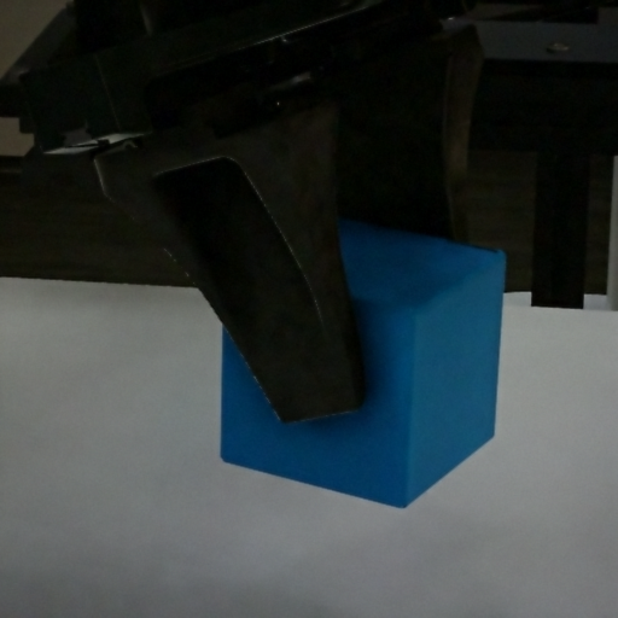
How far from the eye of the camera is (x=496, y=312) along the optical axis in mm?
525

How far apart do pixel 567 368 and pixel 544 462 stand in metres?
0.075

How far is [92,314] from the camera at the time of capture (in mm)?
738

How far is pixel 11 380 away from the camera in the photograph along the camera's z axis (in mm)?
681

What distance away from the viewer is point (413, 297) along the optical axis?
49.0 centimetres

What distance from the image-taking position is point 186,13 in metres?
0.487

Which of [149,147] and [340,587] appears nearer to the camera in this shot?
[149,147]

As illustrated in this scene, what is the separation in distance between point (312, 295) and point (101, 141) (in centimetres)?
6.3

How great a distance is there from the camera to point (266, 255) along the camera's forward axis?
489mm

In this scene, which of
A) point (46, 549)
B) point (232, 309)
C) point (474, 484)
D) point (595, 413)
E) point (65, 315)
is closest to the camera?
point (232, 309)

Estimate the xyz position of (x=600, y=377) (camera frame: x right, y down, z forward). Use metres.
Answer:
(0.092, 0.022, 0.689)

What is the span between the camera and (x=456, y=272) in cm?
50.7

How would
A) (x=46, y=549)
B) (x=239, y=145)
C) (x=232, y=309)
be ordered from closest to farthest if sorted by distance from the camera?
1. (x=239, y=145)
2. (x=232, y=309)
3. (x=46, y=549)

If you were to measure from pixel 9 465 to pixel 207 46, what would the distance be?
0.662ft

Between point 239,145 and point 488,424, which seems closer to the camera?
point 239,145

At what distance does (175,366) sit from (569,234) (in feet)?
1.875

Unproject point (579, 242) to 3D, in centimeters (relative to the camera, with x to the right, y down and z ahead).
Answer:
(15.3, -3.8, 123.0)

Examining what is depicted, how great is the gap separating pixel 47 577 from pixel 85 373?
13.9cm

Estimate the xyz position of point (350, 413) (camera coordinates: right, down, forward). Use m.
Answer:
(0.010, 0.024, 0.499)

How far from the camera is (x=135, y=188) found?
0.481 m

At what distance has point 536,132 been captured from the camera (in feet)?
2.715

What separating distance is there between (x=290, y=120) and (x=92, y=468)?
19.1 centimetres

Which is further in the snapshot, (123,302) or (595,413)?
(123,302)
